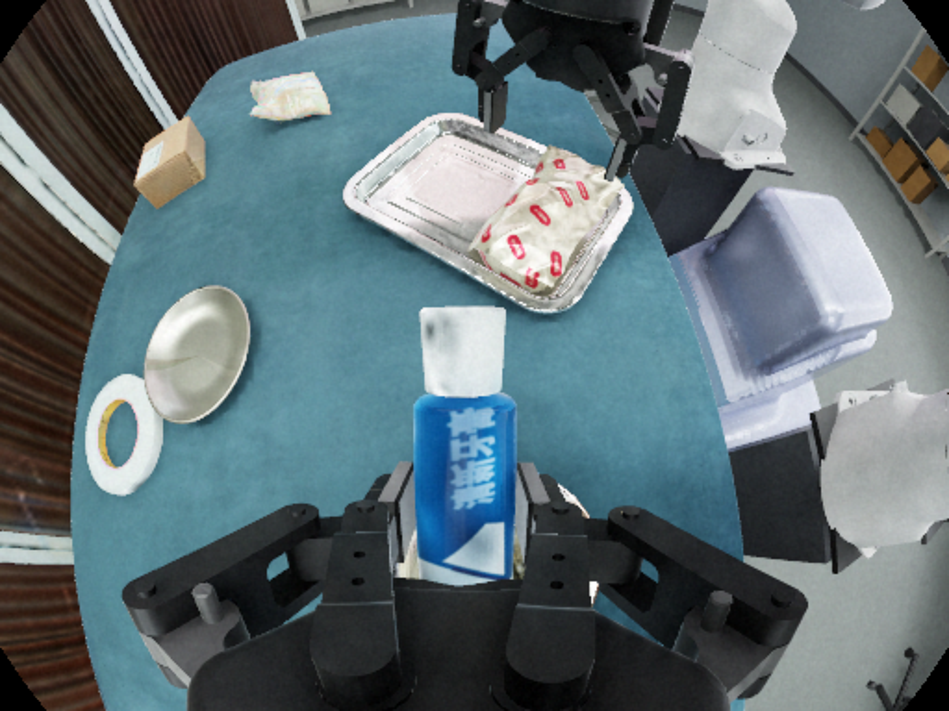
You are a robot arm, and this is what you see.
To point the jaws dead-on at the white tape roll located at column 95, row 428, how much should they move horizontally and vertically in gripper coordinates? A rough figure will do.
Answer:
Aligning the claw with the white tape roll located at column 95, row 428 in the tool frame takes 39 centimetres to the left and 4 centimetres down.
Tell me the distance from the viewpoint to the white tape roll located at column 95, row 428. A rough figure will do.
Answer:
26 centimetres from the camera.
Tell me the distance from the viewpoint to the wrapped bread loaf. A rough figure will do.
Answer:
28 centimetres from the camera.
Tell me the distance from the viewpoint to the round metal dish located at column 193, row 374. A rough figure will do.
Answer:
29 centimetres from the camera.
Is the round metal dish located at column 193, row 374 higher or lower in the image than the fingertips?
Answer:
In the image, the round metal dish located at column 193, row 374 appears higher than the fingertips.
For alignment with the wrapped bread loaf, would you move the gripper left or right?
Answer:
I'm going with right.
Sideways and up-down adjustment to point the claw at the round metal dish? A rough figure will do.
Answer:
Move the gripper 26 centimetres to the left and 2 centimetres up.
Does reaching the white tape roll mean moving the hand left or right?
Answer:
Looks like left.
